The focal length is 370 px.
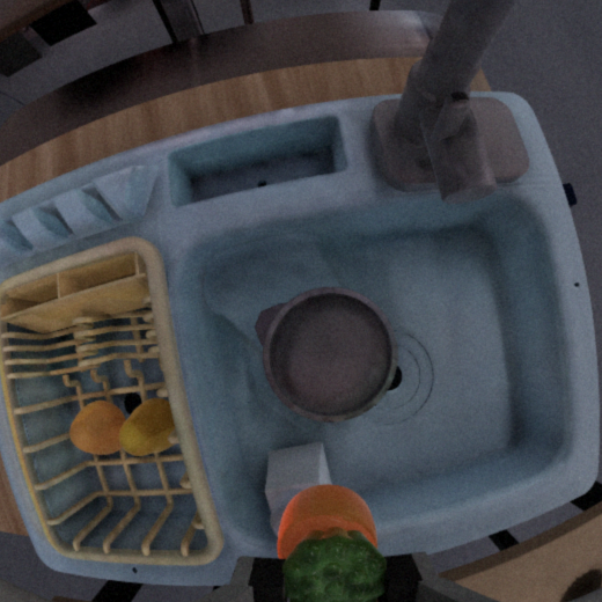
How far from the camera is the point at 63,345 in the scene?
0.692 feet

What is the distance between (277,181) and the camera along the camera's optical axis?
8.63 inches

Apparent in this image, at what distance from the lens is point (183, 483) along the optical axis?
0.546 feet

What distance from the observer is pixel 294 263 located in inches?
9.03

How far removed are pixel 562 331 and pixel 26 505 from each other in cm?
36.2

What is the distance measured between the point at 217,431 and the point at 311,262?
0.385 feet

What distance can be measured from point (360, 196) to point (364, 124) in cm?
4.3

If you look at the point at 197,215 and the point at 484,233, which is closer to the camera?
the point at 197,215

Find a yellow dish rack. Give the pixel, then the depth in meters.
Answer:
[124,270], 0.205 meters

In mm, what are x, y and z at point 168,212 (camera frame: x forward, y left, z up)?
(181, 70, 47)

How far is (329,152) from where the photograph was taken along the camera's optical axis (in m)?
0.219

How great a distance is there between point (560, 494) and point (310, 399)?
171mm

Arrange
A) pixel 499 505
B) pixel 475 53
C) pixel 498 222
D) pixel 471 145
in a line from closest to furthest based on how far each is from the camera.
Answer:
pixel 475 53 → pixel 471 145 → pixel 499 505 → pixel 498 222

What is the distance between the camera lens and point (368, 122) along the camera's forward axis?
181mm

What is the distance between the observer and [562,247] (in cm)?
17.3

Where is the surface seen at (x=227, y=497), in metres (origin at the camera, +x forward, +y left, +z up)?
(0.182, 0.042, -0.109)

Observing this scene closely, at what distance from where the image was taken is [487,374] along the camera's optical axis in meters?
0.223

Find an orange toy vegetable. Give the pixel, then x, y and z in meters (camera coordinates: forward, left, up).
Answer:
(318, 536), at (0.091, -0.005, -0.068)

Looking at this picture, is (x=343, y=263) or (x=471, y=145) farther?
(x=343, y=263)
